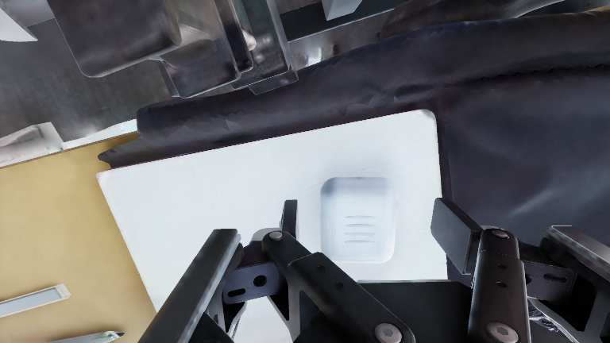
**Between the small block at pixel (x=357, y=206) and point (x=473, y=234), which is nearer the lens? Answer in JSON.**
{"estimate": "point (x=473, y=234)"}

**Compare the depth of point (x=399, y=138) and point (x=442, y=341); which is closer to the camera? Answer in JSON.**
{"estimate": "point (x=442, y=341)"}

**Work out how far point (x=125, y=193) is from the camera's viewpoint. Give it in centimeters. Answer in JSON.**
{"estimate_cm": 18.6}

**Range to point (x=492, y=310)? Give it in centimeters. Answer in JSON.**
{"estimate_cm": 7.3}

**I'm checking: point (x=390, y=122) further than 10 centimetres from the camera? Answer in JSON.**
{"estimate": true}

